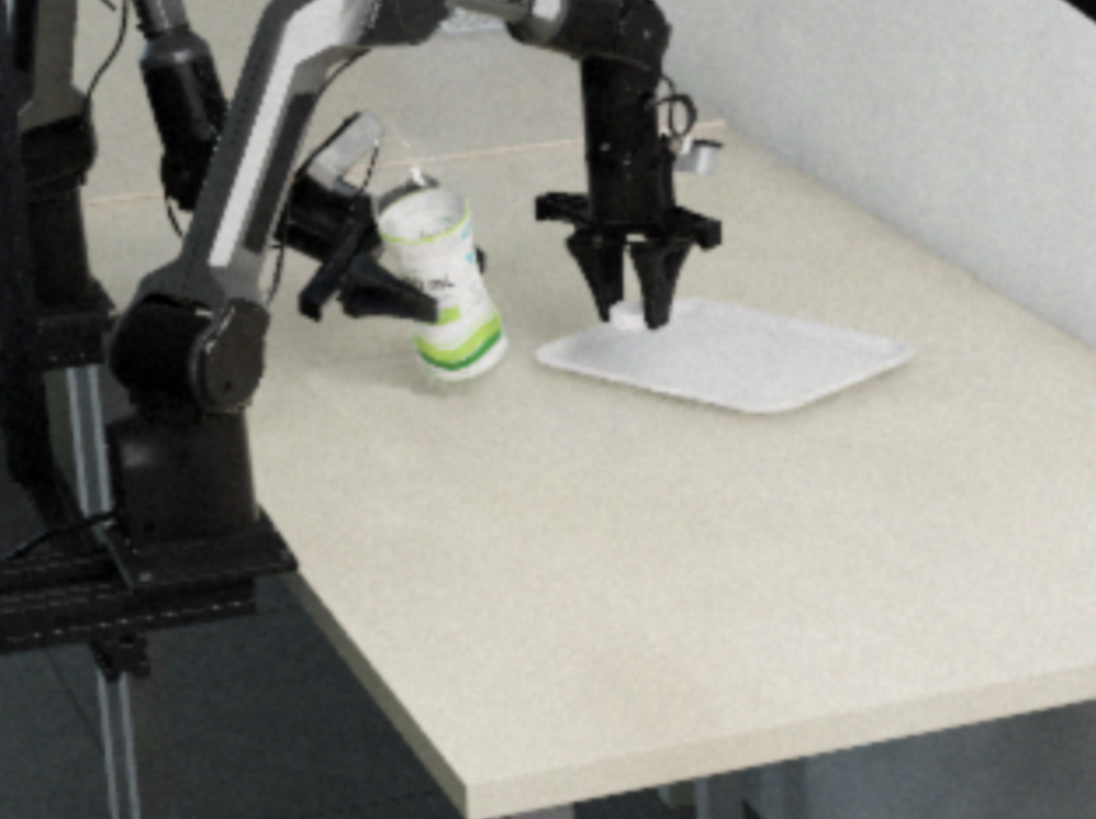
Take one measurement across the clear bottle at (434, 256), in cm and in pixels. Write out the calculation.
True size ≈ 22.3 cm
Opposite edges: (392, 116), (474, 384)
Apparent size = sqrt((474 - 392)^2 + (384 - 116)^2) = 280 px
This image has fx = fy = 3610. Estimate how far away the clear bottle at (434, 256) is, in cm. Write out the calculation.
Distance = focal length * true size / apparent size = 3610 * 22.3 / 280 = 287.5 cm
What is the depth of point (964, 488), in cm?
258.3
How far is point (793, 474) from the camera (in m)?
2.62
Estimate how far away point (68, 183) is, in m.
2.95
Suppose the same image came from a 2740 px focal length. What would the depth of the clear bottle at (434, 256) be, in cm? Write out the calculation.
Distance = focal length * true size / apparent size = 2740 * 22.3 / 280 = 218.2 cm
